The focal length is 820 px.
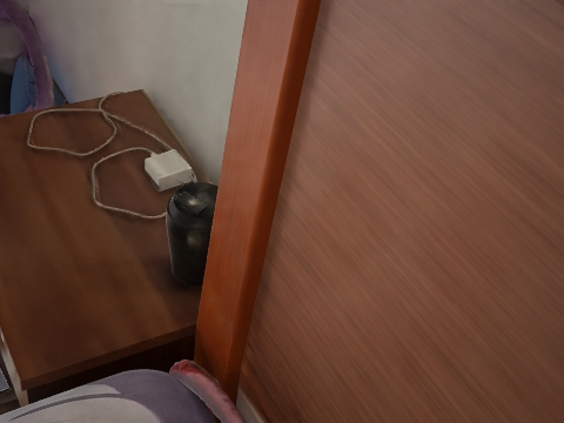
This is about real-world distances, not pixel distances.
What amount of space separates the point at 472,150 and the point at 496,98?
0.045 meters

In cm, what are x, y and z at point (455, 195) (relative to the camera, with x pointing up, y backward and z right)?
(1.2, -60.7, 12.7)

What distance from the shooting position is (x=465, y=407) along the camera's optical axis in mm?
646

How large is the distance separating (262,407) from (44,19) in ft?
4.491

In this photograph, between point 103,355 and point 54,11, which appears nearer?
point 103,355

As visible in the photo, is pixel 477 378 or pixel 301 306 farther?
pixel 301 306

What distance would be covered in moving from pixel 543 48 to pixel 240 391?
652 mm

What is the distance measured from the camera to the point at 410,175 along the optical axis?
647 millimetres

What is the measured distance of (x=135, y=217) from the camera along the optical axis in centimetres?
120.4

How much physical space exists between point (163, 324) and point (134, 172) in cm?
31.9

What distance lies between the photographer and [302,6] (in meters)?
0.697

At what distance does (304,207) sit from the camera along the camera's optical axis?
0.797m

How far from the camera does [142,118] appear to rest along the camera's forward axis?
54.97 inches

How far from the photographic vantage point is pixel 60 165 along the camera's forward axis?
1.275 m

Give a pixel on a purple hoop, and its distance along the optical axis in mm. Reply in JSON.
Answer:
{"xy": [7, 9], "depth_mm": 1969}

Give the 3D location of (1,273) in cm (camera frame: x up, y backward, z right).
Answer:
(-8.3, -108.9, -37.8)

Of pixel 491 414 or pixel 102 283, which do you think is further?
pixel 102 283

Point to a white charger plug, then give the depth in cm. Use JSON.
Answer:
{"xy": [173, 168], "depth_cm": 125.7}

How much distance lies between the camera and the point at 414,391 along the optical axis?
2.304 feet
